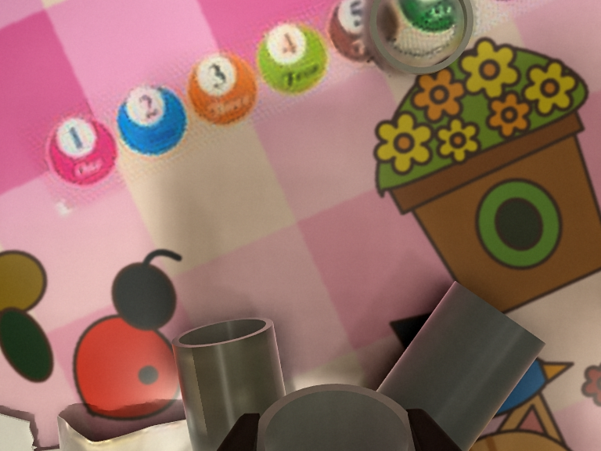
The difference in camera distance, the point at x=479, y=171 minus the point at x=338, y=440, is 62 mm.
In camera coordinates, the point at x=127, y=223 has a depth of 181 mm.
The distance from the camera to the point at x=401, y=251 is 183 mm.
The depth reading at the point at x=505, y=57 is 179 mm.
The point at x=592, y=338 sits 186 mm from the camera.
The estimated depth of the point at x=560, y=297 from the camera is 185 mm.
